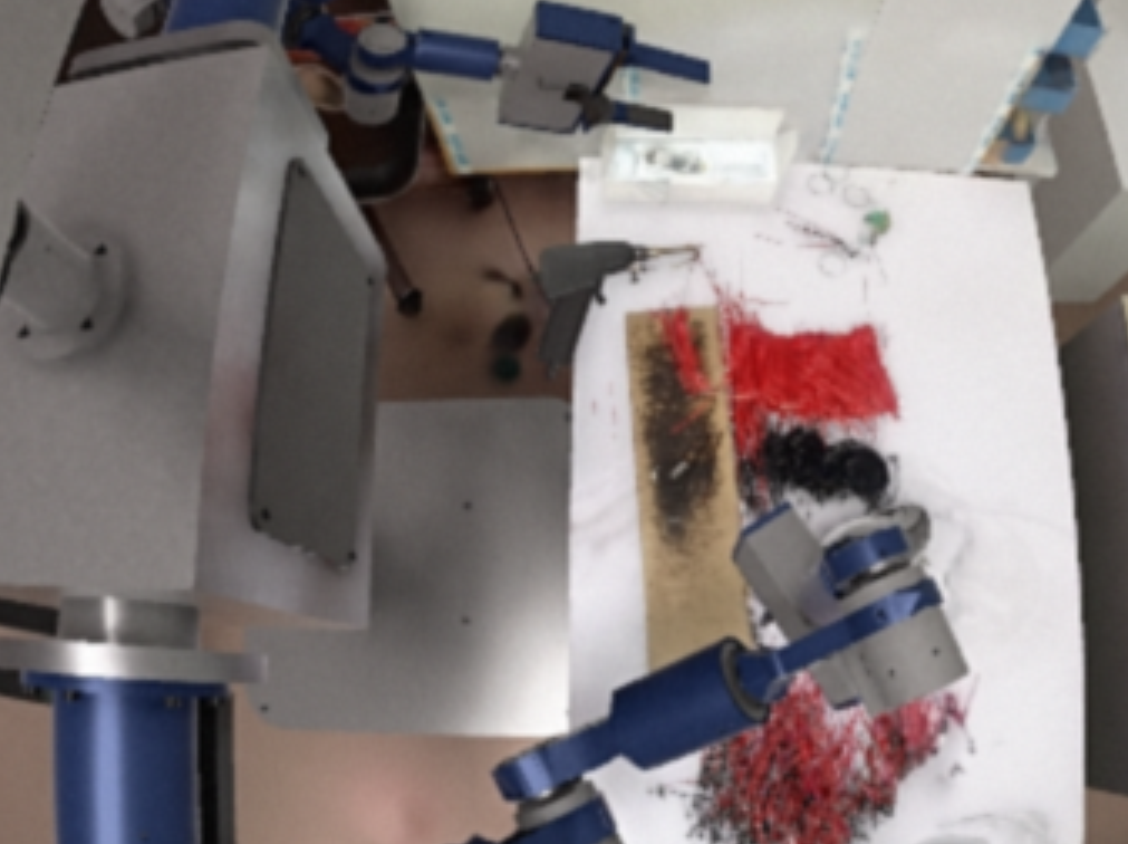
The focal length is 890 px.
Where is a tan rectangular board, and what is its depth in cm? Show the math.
Position in the image: (674, 591)
Edges: (636, 491), (739, 482)
Span in pixels = √((739 - 636)² + (491 - 482)²) = 103 px
Physical span ≈ 11.3 cm
Depth = focal length × physical span / span in pixels = 890 × 11.3 / 103 = 97.6 cm
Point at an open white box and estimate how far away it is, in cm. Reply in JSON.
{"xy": [707, 142], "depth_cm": 100.7}
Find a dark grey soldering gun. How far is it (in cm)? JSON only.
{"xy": [570, 286], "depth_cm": 99.1}
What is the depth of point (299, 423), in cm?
46.1
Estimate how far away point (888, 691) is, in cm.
47.0
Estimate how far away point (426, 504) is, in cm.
134.1
